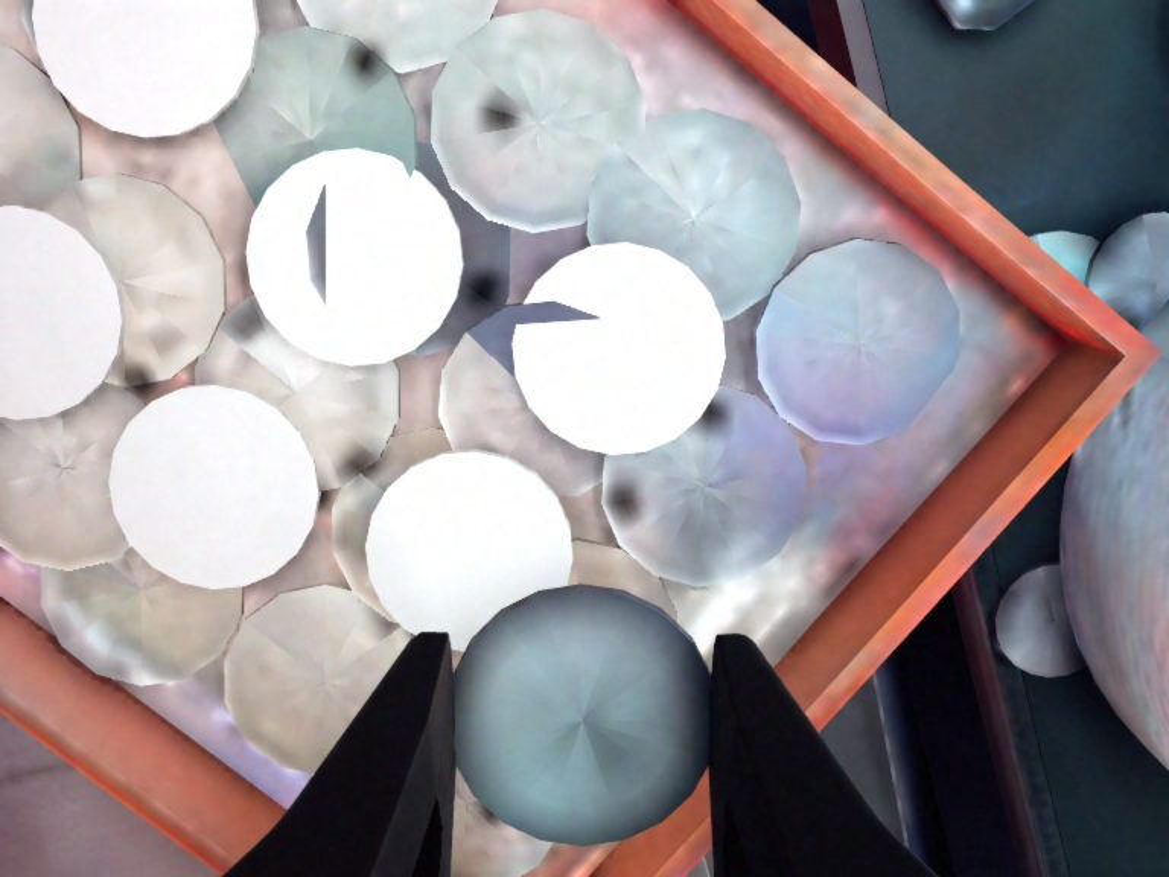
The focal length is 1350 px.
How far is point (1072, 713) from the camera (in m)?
0.274
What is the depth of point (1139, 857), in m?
0.280
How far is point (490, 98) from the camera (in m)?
0.161
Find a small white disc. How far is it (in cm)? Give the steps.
Location: (245, 469)
Edge pixels: (173, 391), (254, 581)
Span in the image = √((254 - 173)² + (581 - 391)²) = 207 px
Actual span ≈ 2.6 cm
Depth = focal length × actual span / span in the image = 1350 × 2.6 / 207 = 17.0 cm
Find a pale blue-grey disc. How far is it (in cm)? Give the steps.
Location: (597, 759)
Edge pixels: (582, 584), (582, 846)
Span in the image = 846 - 584 = 262 px
Actual span ≈ 2.6 cm
Depth = focal length × actual span / span in the image = 1350 × 2.6 / 262 = 13.4 cm
